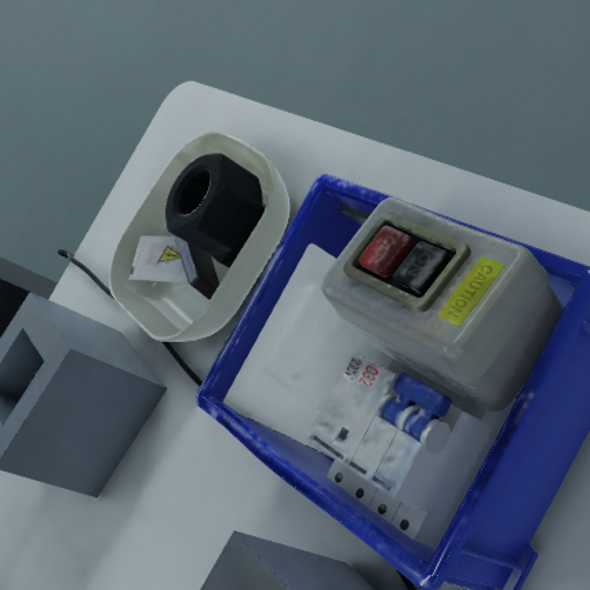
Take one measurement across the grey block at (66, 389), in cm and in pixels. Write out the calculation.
Actual size ≈ 12.5 cm
Endpoints: (13, 474), (107, 326)
Size in pixels = sqrt((107 - 13)^2 + (474 - 326)^2) = 175 px
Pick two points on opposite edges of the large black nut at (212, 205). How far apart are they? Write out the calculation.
Actual size ≈ 6.0 cm
Endpoints: (188, 242), (240, 165)
Size in pixels = sqrt((240 - 188)^2 + (242 - 165)^2) = 93 px
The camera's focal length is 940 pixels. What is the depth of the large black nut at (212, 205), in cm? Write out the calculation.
Distance from the camera = focal length * actual size / size in pixels = 940 * 6.0 / 93 = 60.6 cm
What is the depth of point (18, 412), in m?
0.597
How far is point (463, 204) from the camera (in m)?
0.527
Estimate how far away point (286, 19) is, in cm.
219.1
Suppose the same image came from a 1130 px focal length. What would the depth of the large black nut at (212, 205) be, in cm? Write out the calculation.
Distance from the camera = focal length * actual size / size in pixels = 1130 * 6.0 / 93 = 72.9 cm
